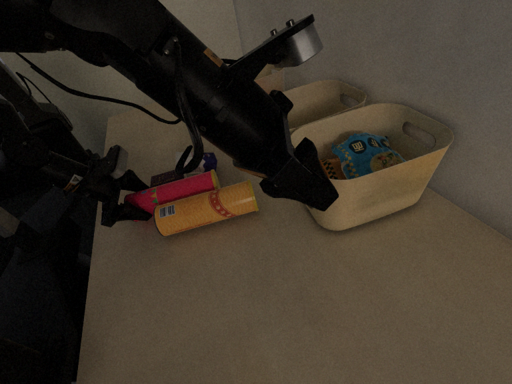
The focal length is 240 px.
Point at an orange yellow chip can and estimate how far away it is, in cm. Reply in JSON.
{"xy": [235, 196], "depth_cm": 48.0}
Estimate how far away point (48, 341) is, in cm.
35.6
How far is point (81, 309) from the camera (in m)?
0.713
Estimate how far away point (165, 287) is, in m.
0.433
